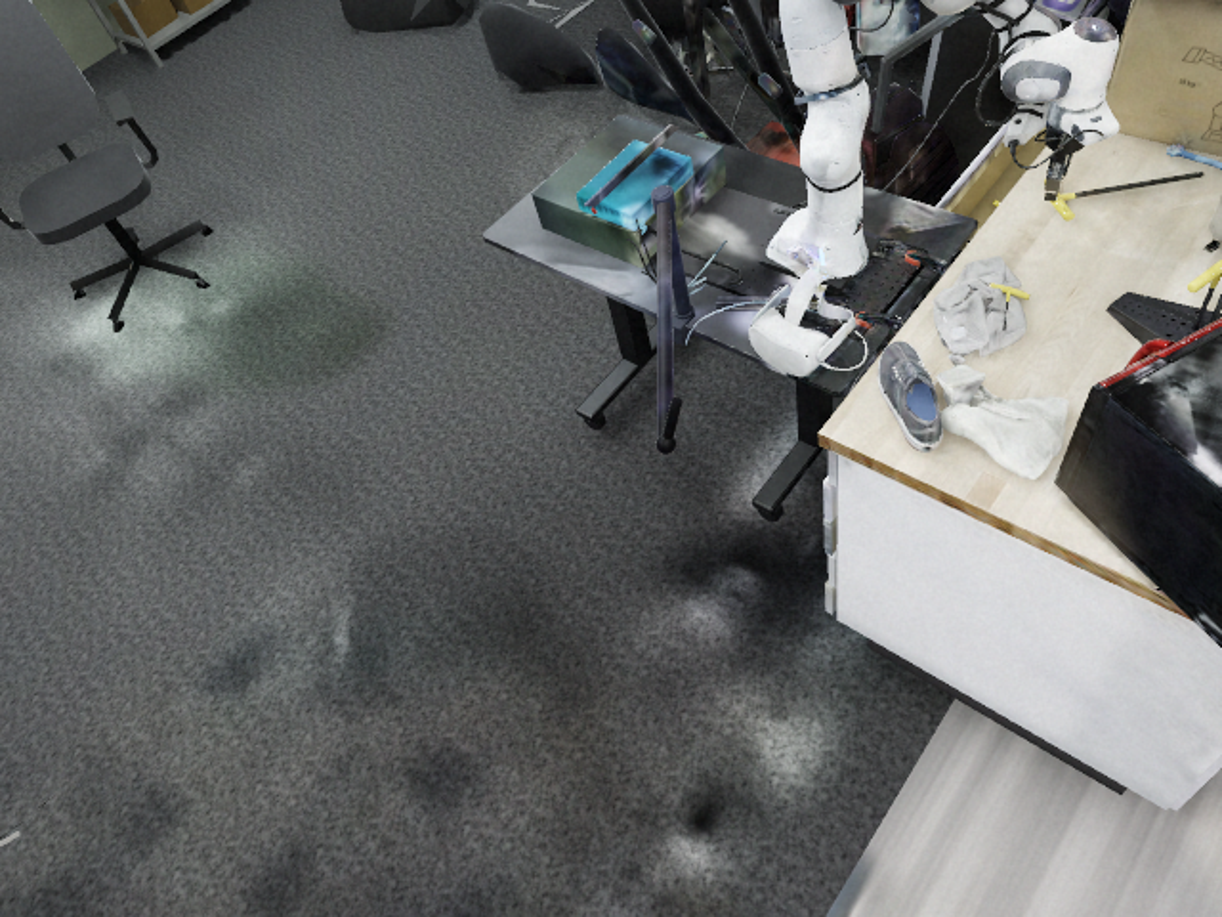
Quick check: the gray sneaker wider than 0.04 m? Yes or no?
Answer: Yes
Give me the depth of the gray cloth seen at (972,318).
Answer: 1.68 m
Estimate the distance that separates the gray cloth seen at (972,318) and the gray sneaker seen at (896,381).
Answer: 0.21 m
